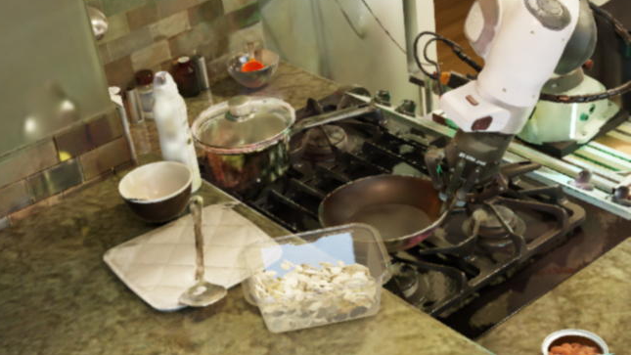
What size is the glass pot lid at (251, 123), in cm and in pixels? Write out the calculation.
True span ≈ 19.1 cm
Endpoints: (191, 123), (293, 123)
Apparent span = 293 − 191 = 102 px
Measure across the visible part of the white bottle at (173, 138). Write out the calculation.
True span ≈ 5.1 cm
Endpoints: (159, 142), (191, 135)
Apparent span = √((191 − 159)² + (142 − 135)²) = 33 px
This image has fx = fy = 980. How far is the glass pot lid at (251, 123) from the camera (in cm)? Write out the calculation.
Distance from the camera = focal length × true span / apparent span = 980 × 19.1 / 102 = 183.5 cm
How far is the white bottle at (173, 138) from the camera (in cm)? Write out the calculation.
Distance from the camera = focal length × true span / apparent span = 980 × 5.1 / 33 = 151.5 cm
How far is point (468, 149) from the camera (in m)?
1.379
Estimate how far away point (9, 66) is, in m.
1.495
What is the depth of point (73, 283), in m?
1.420
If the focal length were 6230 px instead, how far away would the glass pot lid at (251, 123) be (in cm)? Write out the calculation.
Distance from the camera = focal length × true span / apparent span = 6230 × 19.1 / 102 = 1166.6 cm
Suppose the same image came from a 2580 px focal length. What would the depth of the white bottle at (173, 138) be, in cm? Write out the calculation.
Distance from the camera = focal length × true span / apparent span = 2580 × 5.1 / 33 = 398.7 cm
